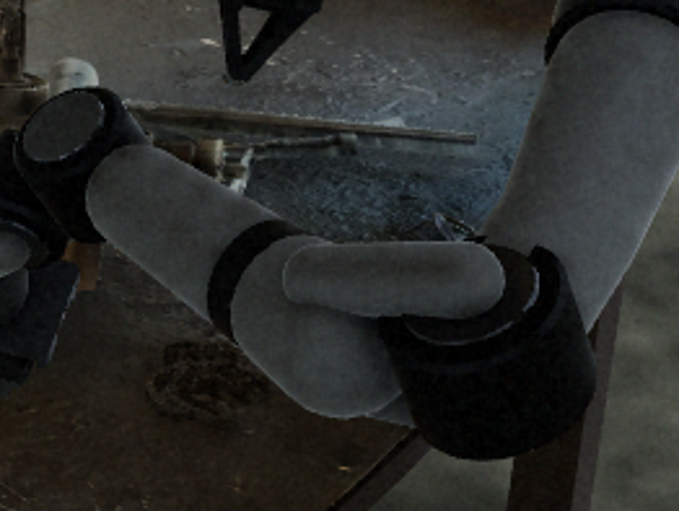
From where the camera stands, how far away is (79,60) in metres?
2.319

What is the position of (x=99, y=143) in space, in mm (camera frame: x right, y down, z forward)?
(-121, -56, 1533)

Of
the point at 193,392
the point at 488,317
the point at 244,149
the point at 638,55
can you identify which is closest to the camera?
the point at 488,317

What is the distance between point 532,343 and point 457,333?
0.034 meters

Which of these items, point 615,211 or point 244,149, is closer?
point 615,211

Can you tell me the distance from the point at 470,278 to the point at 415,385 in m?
0.055

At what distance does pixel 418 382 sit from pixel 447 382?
0.053 feet

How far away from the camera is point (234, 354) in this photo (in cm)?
202.1

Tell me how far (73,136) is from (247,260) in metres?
0.156

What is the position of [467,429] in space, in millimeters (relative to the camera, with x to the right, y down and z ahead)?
(57, 77, 1359)

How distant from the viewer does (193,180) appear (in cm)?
149.2

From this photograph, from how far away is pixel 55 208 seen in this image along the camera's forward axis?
5.101 feet

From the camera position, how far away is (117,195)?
1507mm

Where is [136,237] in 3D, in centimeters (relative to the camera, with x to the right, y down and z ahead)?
(-10.0, -0.9, 149.3)

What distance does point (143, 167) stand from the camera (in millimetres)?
1509

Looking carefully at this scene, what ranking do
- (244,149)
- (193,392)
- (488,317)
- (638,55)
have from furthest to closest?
1. (244,149)
2. (193,392)
3. (638,55)
4. (488,317)

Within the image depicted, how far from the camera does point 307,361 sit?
4.543 feet

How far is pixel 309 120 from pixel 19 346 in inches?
25.39

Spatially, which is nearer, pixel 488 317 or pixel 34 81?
pixel 488 317

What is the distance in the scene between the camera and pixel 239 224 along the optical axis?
145.2 cm

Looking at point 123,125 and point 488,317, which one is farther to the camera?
point 123,125

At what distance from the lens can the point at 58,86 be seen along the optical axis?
7.475 feet

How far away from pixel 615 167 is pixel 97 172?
274mm
